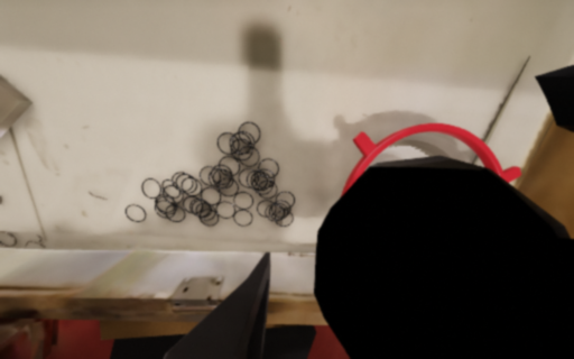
The approach-axis offset between the TCP and the thin grey metal rod is 0.072 m.
The in-plane displacement between the gripper axis and the thin grey metal rod amounts to 0.170 m to the right and 0.093 m up.
Aligning the TCP with the point at (318,114) requires a shift to the right.
The gripper's remaining advance to be level with the point at (167,51) is 0.068 m.
The gripper is lined up with the point at (167,51) once it moves 0.099 m to the left and 0.133 m up.
